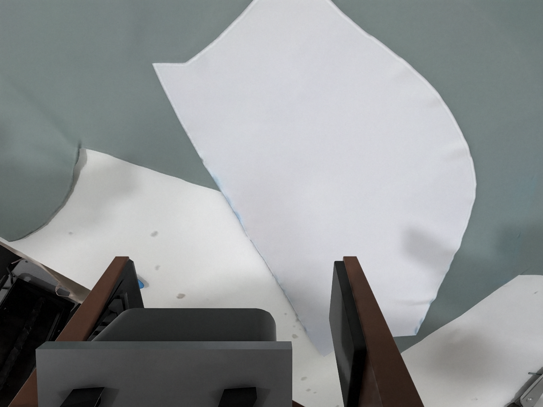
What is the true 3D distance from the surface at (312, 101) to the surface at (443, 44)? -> About 0.093 m
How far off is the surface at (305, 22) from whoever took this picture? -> About 0.246 m
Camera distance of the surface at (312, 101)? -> About 0.274 m
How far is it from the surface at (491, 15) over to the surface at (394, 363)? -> About 0.254 m
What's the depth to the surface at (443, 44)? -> About 0.263 m
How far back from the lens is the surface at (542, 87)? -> About 0.287 m
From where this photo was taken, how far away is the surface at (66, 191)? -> About 0.296 m
